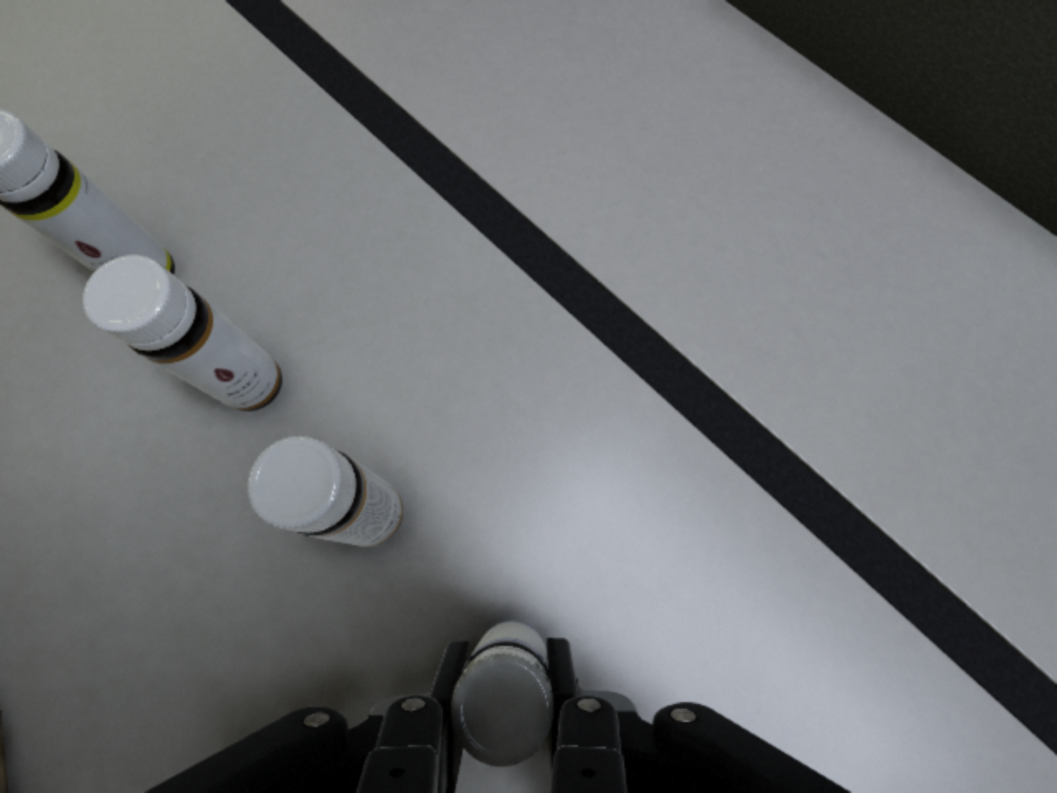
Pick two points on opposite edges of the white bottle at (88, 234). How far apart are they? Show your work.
True span: about 2.3 cm
Endpoints: (71, 254), (117, 204)
Apparent span = sqrt((117 - 71)^2 + (254 - 204)^2) = 68 px
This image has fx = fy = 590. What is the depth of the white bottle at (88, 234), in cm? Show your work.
Depth = focal length * true span / apparent span = 590 * 2.3 / 68 = 20.0 cm
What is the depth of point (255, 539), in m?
0.215
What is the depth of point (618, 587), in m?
0.212
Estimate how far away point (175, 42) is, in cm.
28.0
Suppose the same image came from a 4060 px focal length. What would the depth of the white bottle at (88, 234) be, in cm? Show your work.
Depth = focal length * true span / apparent span = 4060 * 2.3 / 68 = 137.3 cm
